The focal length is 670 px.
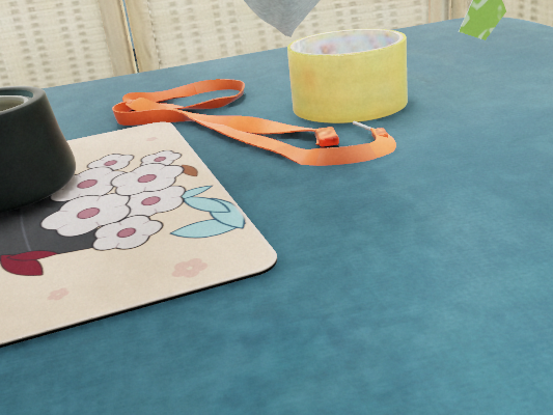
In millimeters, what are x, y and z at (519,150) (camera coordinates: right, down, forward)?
(149, -35, 412)

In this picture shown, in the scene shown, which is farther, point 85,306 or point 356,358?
point 85,306

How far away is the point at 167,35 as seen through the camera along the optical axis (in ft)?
3.410

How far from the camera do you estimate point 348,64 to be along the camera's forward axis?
473 millimetres

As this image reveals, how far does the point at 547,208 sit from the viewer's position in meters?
0.341

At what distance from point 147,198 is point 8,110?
0.311ft

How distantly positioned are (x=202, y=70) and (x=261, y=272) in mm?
432

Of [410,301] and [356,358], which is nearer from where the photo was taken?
[356,358]

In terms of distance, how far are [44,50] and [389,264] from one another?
833mm

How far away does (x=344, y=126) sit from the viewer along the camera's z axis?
19.21 inches

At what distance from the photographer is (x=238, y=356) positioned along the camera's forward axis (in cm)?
25.6

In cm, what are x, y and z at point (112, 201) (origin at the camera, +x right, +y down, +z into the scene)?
(-9.8, -0.3, 39.8)

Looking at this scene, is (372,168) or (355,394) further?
(372,168)

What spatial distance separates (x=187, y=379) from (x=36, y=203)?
0.680 ft

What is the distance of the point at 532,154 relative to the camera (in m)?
0.405

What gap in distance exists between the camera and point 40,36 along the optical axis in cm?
98.1

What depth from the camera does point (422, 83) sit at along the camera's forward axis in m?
0.566
